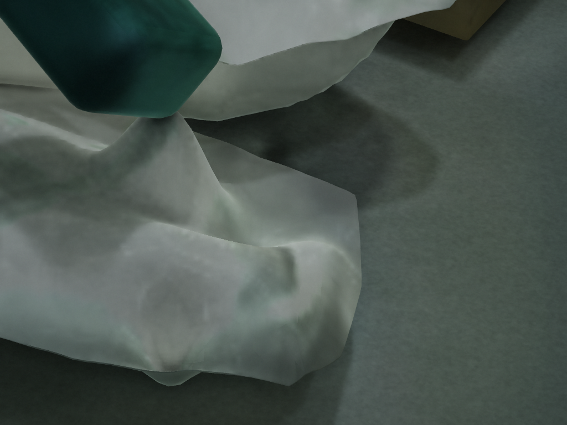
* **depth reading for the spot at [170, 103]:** 56 centimeters
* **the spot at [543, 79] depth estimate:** 75 centimeters
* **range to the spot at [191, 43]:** 55 centimeters
